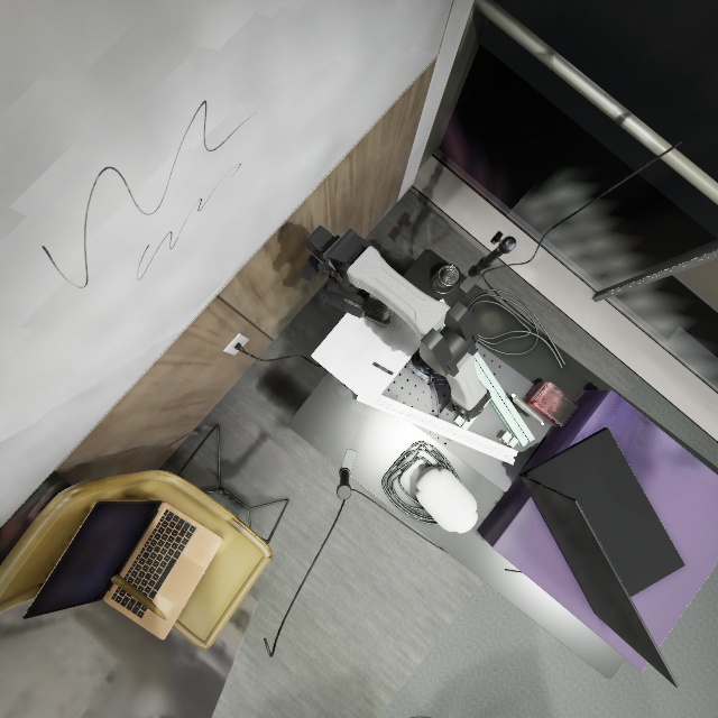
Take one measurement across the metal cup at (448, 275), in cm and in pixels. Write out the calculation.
Real size ~ 8.8 cm
Endpoints: (434, 290), (457, 267)
Apparent size = sqrt((457 - 434)**2 + (290 - 267)**2) = 33 px
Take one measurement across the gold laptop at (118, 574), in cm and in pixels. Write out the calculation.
Real size ~ 35.8 cm
Endpoints: (69, 543), (180, 614)
Apparent size = sqrt((180 - 69)**2 + (614 - 543)**2) = 132 px
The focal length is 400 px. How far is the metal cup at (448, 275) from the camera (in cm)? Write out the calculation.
Distance from the camera = focal length * real size / apparent size = 400 * 8.8 / 33 = 106.7 cm
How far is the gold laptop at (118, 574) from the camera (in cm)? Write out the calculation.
Distance from the camera = focal length * real size / apparent size = 400 * 35.8 / 132 = 108.5 cm
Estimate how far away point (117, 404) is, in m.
1.030
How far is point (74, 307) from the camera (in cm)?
64.9
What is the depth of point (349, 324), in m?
1.032
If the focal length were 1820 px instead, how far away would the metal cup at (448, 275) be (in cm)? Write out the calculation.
Distance from the camera = focal length * real size / apparent size = 1820 * 8.8 / 33 = 485.3 cm
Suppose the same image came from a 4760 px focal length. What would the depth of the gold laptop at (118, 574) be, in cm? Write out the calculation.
Distance from the camera = focal length * real size / apparent size = 4760 * 35.8 / 132 = 1291.0 cm
